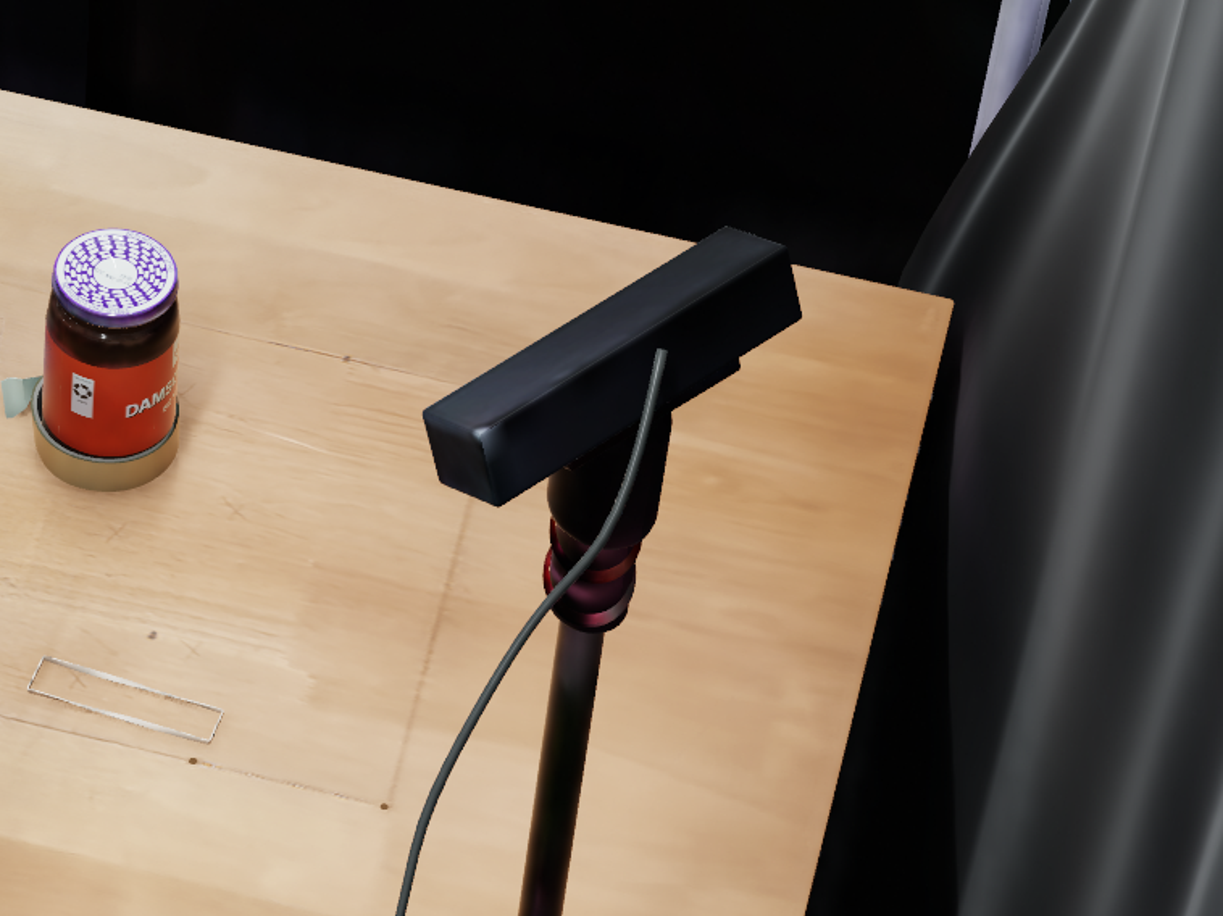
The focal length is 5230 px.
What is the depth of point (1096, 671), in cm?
257.1
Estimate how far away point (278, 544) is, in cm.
281.2
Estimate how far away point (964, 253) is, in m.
3.017
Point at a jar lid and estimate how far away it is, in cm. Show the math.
Location: (100, 273)
Endpoints: (51, 278), (177, 278)
Span in the image = 177 - 51 = 126 px
True span ≈ 6.6 cm
Distance = focal length · true span / span in the image = 5230 · 6.6 / 126 = 274.0 cm
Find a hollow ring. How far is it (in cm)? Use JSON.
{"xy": [55, 457], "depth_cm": 281.9}
